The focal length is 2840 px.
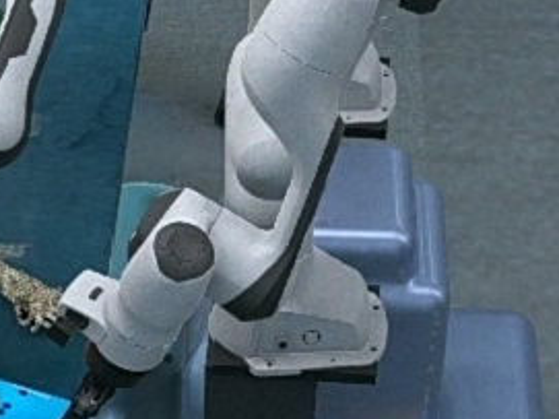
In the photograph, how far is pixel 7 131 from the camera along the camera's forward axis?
3264 millimetres

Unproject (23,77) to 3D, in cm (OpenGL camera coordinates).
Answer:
(-29.6, 15.3, -329.1)

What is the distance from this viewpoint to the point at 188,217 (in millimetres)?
3100

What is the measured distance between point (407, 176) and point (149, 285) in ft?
2.687

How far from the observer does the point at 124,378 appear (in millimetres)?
3174

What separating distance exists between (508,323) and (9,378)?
3.410 ft

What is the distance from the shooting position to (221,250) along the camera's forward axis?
10.250 feet

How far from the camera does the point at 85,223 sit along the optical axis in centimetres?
372.9

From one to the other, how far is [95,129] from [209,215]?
2.581ft

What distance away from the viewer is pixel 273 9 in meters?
3.047

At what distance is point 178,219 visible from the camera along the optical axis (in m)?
3.085

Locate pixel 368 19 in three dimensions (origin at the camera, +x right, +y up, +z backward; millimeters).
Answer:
(95, 203, -3042)

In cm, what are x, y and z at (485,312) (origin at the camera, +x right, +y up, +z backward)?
(31.2, -15.6, -429.6)

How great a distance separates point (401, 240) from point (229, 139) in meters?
0.463

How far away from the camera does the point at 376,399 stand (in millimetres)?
3821

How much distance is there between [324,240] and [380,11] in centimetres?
53.8

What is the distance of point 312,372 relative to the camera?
3501 mm
